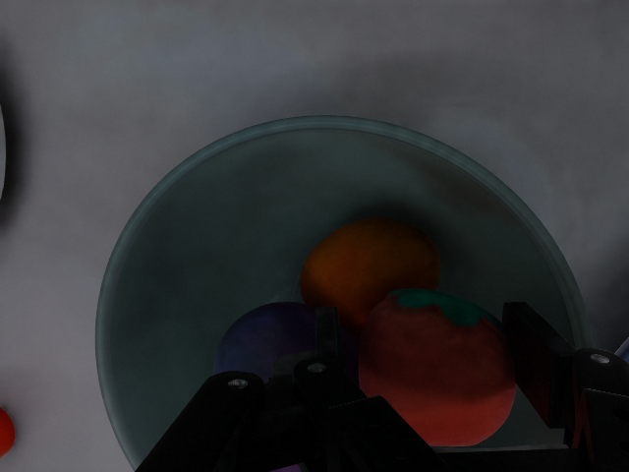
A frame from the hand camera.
The distance between the lens and the point at x=362, y=207 is 22.8 cm.
Comparing the point at x=325, y=399 with the red toy strawberry near x=415, y=349, the object at greater depth is the red toy strawberry near x=415, y=349.
Checking the point at x=559, y=387 against the point at x=208, y=7, the farther from the camera turns out to be the point at x=208, y=7.
Of the point at x=122, y=234 and the point at x=365, y=213, the one nearer the lens is the point at x=122, y=234.
Along the camera's viewing axis, the point at x=362, y=215 is 23.1 cm out.
The segment joining the red toy strawberry near x=415, y=349 and the point at x=365, y=213 has a length of 9.2 cm.
